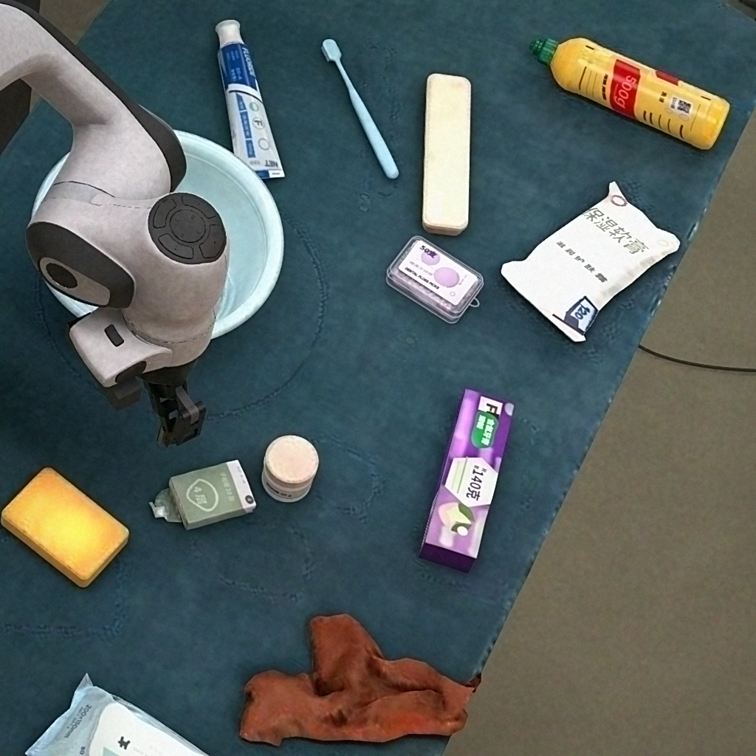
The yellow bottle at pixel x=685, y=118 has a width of 6 cm.
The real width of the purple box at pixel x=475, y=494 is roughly 6 cm.
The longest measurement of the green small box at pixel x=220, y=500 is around 10 cm.
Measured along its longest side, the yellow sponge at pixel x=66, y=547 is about 12 cm.
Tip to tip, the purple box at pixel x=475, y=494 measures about 20 cm.
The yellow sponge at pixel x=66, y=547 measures 8 cm across.
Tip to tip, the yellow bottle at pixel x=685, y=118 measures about 21 cm.
